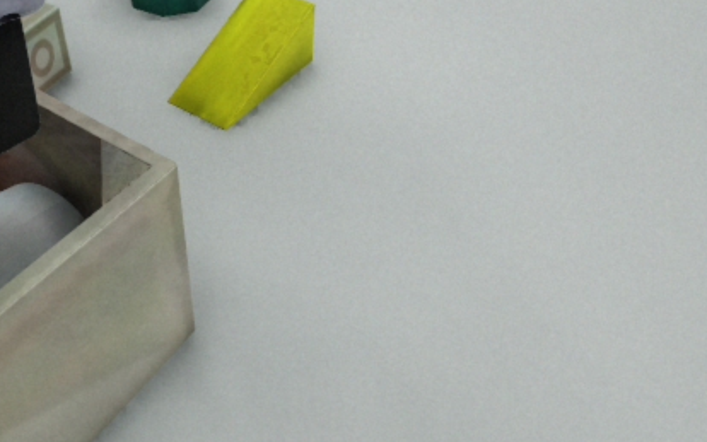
further back: point (270,350) or the yellow wedge at (234,74)	the yellow wedge at (234,74)
further back: point (501,43) or point (540,279)	point (501,43)
further back: point (501,200) or point (178,234)	point (501,200)
camera range to point (245,98)	247 mm
point (188,125) depth value	245 mm
